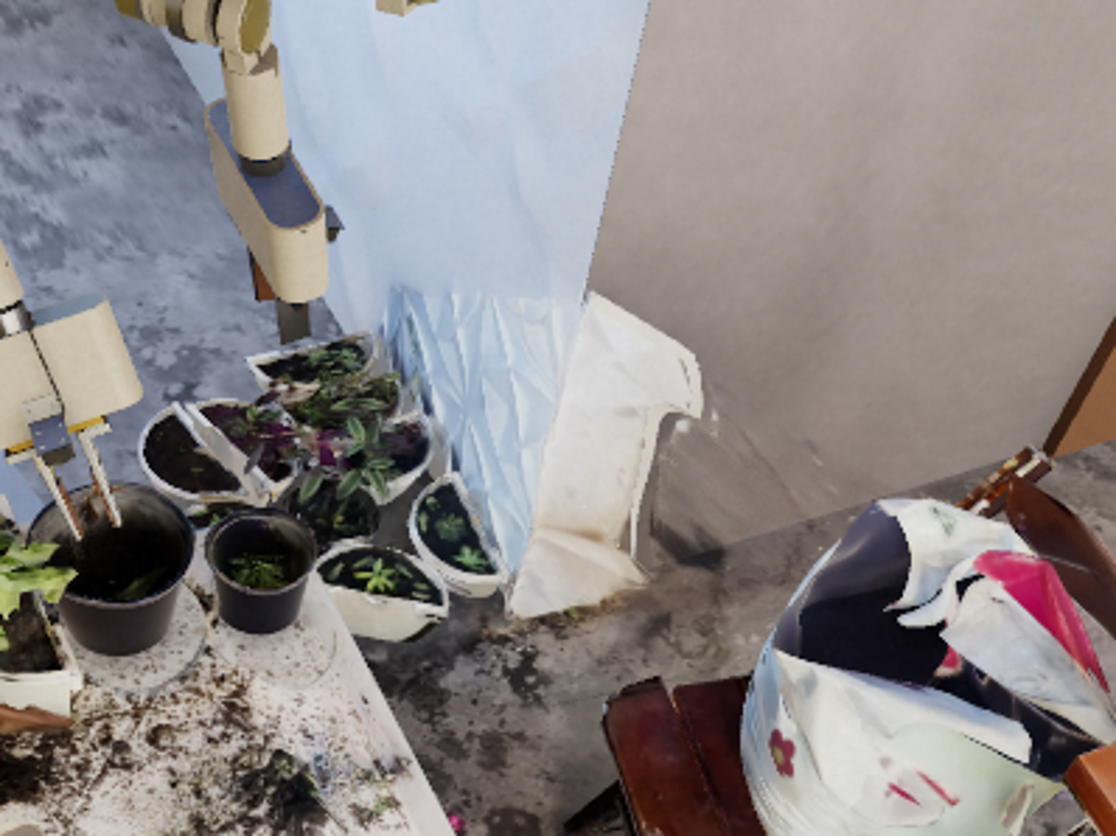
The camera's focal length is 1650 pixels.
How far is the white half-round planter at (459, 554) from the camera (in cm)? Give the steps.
Physical size ~ 19.1 cm
Opposite edges: (426, 488), (480, 597)
Apparent size = sqrt((480 - 426)**2 + (597 - 488)**2) = 122 px
Depth = focal length * physical size / apparent size = 1650 * 19.1 / 122 = 258.3 cm
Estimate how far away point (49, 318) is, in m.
1.262
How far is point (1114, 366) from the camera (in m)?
2.832
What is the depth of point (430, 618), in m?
2.412
